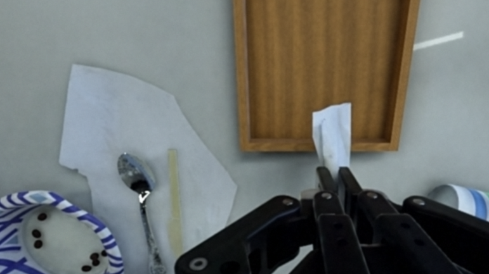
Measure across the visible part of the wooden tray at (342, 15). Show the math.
Physical size ≈ 13.4 cm
Opposite edges: (246, 17), (399, 16)
Apparent size = √((399 - 246)² + (17 - 16)²) = 153 px
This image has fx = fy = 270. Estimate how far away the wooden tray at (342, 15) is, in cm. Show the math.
Distance from the camera = focal length · physical size / apparent size = 270 · 13.4 / 153 = 23.6 cm
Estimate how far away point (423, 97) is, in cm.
26.2
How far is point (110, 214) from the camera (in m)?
0.304
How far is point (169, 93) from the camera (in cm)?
26.2
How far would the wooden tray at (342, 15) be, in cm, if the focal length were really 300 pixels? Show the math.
Distance from the camera = focal length · physical size / apparent size = 300 · 13.4 / 153 = 26.3 cm
